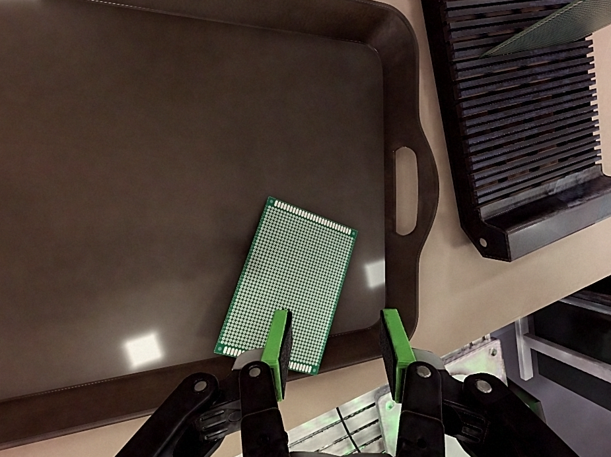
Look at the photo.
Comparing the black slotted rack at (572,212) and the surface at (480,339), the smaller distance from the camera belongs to the black slotted rack at (572,212).
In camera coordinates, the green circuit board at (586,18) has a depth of 219 millimetres.
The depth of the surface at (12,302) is 185 millimetres.
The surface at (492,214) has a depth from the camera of 263 millimetres.
